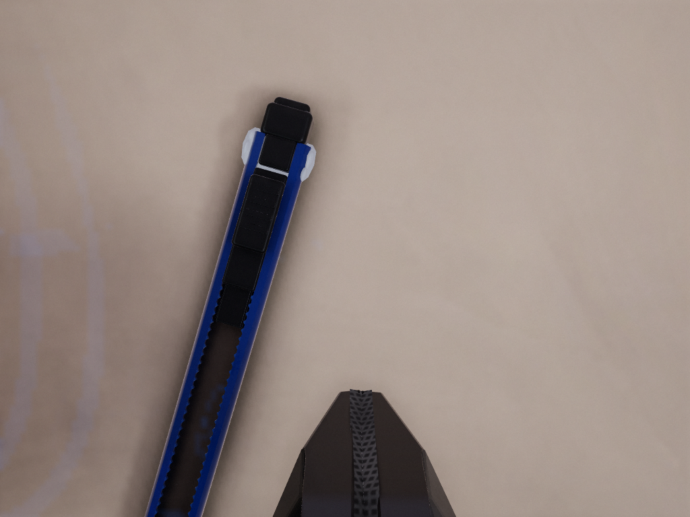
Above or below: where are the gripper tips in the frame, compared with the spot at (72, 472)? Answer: above
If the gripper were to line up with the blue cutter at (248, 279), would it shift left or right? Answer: left
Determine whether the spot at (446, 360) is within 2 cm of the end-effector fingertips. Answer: no
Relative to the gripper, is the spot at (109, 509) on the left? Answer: yes
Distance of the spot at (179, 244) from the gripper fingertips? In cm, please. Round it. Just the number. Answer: 7
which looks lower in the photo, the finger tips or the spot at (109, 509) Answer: the spot at (109, 509)
